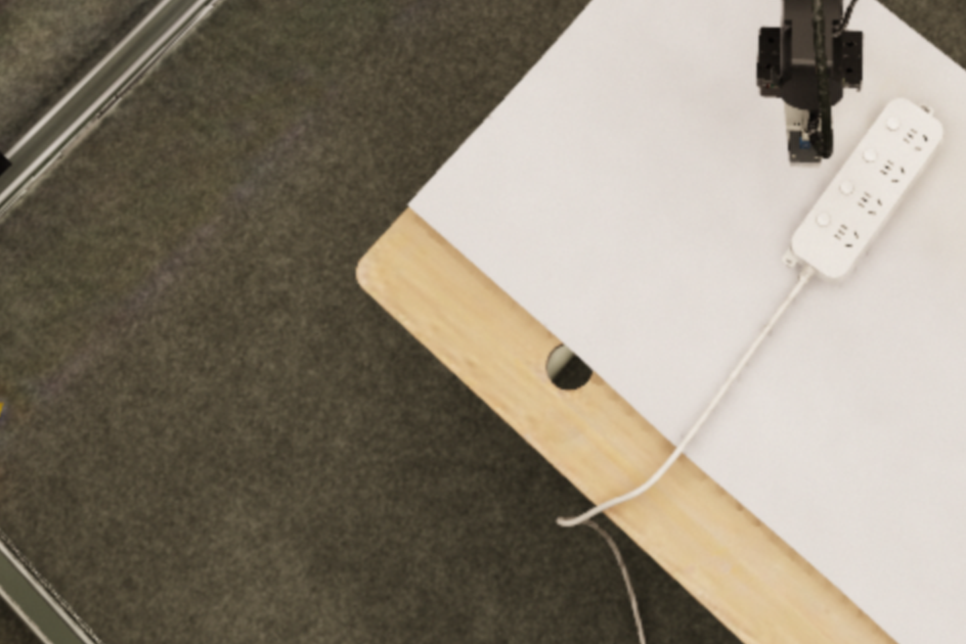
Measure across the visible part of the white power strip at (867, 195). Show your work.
Actual size ≈ 6.9 cm
Edges: (838, 174), (892, 213)
Size in pixels = √((892 − 838)² + (213 − 174)²) = 67 px
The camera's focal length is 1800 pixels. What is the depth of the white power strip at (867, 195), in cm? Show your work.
Distance from the camera = focal length × actual size / size in pixels = 1800 × 6.9 / 67 = 185.4 cm
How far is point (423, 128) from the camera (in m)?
2.65
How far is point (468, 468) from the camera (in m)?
2.51
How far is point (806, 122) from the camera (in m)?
1.67
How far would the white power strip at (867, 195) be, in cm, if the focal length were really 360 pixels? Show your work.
Distance from the camera = focal length × actual size / size in pixels = 360 × 6.9 / 67 = 37.1 cm
